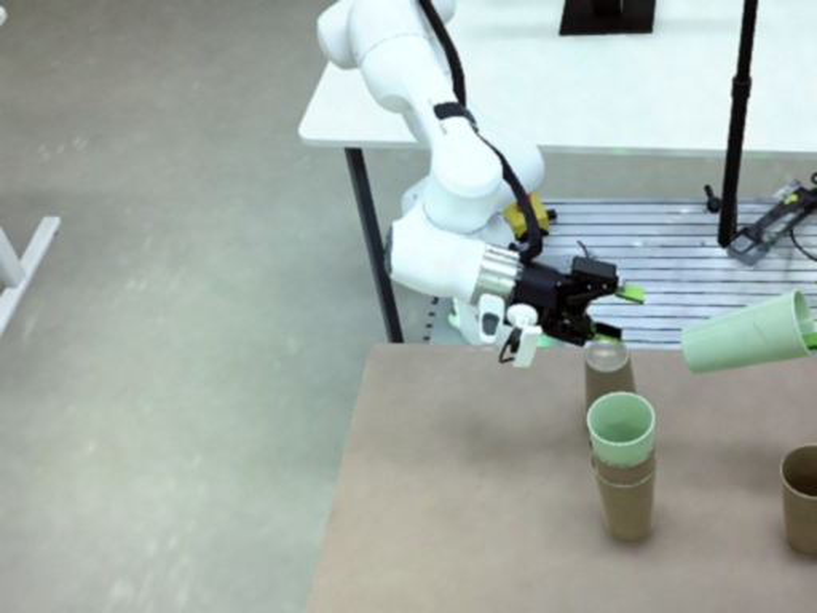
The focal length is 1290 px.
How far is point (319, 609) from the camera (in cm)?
189.9
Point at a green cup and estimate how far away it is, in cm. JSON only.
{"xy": [631, 438], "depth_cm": 181.1}
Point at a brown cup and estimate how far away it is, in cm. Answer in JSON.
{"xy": [637, 510], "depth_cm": 181.4}
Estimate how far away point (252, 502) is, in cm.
317.1
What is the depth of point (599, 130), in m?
2.56
